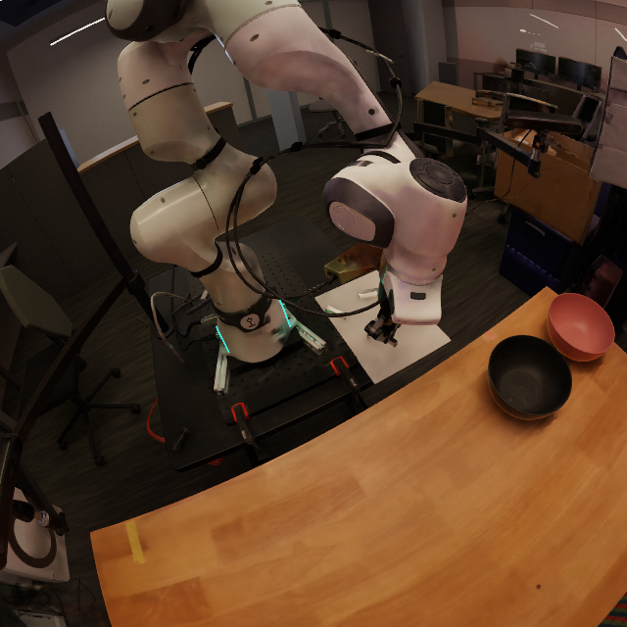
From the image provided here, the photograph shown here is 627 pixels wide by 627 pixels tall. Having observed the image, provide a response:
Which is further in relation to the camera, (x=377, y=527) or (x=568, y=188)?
(x=568, y=188)

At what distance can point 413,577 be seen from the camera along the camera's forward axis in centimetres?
35.5

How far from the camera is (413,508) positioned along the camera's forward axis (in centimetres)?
43.2

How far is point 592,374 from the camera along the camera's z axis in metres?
0.500

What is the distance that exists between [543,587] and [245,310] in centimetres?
70.9

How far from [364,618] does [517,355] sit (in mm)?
542

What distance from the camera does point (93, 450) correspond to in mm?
1287

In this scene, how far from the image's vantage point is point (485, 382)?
1.827 ft

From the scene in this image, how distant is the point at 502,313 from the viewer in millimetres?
1549

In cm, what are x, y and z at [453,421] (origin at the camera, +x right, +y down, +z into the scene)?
(24.7, 19.2, 52.0)

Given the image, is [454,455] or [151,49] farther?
[454,455]

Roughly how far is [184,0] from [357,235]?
1.193ft

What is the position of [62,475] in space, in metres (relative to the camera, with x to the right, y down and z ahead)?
(-1.393, 0.899, 1.273)

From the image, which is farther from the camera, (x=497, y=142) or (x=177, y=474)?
(x=177, y=474)

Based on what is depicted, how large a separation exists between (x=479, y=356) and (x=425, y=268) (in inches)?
12.79

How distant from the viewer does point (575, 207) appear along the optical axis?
3.440 ft

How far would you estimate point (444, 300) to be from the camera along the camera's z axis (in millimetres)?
1692

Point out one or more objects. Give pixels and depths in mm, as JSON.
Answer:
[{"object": "black bowl", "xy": [526, 394], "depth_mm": 515}, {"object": "pink bowl", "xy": [581, 319], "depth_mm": 579}]
